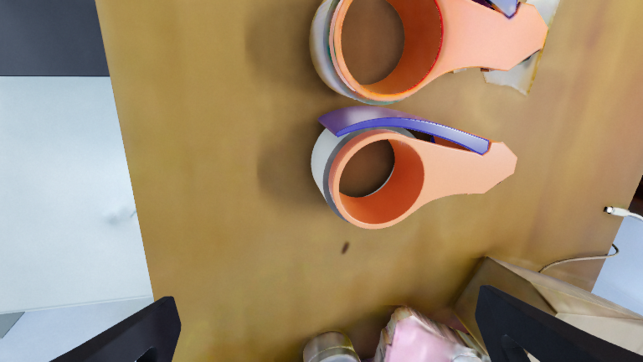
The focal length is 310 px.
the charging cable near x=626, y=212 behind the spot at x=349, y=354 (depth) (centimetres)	5.4
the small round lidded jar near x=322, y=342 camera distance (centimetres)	33.7
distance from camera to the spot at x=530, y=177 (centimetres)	33.7
